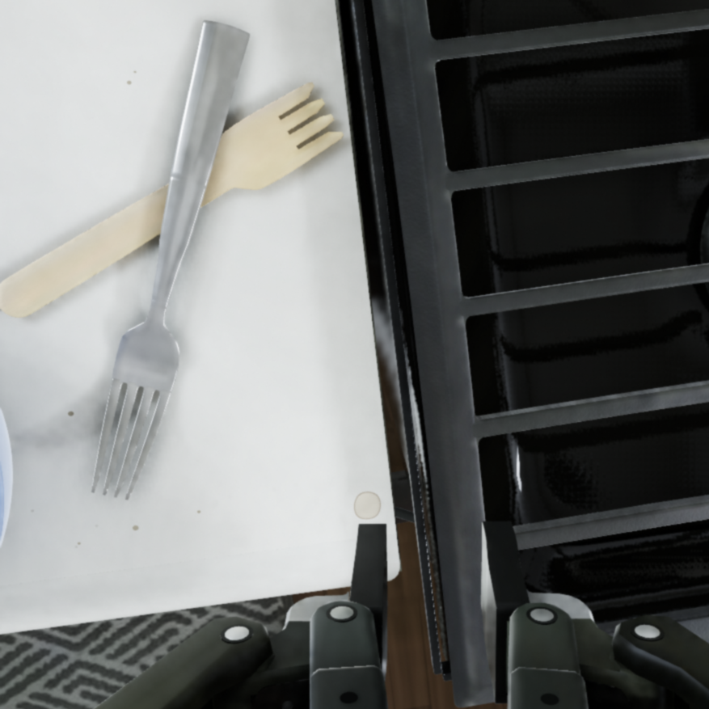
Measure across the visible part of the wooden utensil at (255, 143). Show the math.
True size ~ 2.8 cm
Endpoints: (241, 120), (277, 180)
Size in the image = sqrt((277 - 241)**2 + (180 - 120)**2) = 70 px
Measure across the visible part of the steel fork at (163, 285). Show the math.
True size ~ 20.1 cm
Endpoints: (117, 497), (222, 23)
Size in the image = sqrt((222 - 117)**2 + (497 - 23)**2) = 485 px
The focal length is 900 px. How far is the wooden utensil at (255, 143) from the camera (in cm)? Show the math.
Depth = focal length * true size / size in the image = 900 * 2.8 / 70 = 36.0 cm
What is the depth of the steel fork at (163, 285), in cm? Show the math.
Depth = focal length * true size / size in the image = 900 * 20.1 / 485 = 37.3 cm
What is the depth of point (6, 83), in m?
0.37
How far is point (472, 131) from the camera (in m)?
0.41
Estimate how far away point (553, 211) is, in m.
0.43
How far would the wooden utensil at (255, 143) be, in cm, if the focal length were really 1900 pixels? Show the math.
Depth = focal length * true size / size in the image = 1900 * 2.8 / 70 = 76.0 cm
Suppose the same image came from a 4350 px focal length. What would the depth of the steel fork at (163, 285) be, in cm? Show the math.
Depth = focal length * true size / size in the image = 4350 * 20.1 / 485 = 180.3 cm
